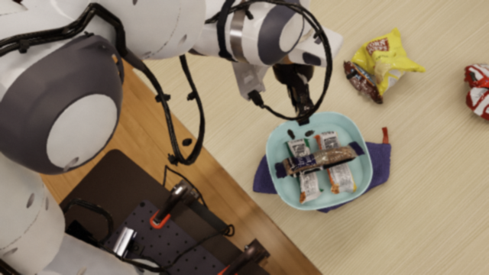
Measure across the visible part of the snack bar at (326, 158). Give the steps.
Real size ≈ 16.0 cm
Edge pixels: (276, 171), (362, 150)
Size in the image = √((362 - 276)² + (171 - 150)²) = 89 px
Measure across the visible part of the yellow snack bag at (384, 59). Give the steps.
Real size ≈ 10.5 cm
Edge pixels: (371, 40), (398, 79)
Size in the image = √((398 - 371)² + (79 - 40)²) = 47 px
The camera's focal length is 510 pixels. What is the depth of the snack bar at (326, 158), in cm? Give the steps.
Depth = focal length × real size / size in the image = 510 × 16.0 / 89 = 91.7 cm
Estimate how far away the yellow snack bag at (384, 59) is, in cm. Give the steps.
Depth = focal length × real size / size in the image = 510 × 10.5 / 47 = 113.9 cm
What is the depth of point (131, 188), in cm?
111.0
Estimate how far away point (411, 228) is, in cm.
101.8
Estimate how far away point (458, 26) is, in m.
1.173
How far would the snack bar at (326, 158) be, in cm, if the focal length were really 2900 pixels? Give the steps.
Depth = focal length × real size / size in the image = 2900 × 16.0 / 89 = 521.3 cm
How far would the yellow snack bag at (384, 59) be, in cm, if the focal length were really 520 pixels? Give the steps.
Depth = focal length × real size / size in the image = 520 × 10.5 / 47 = 116.2 cm
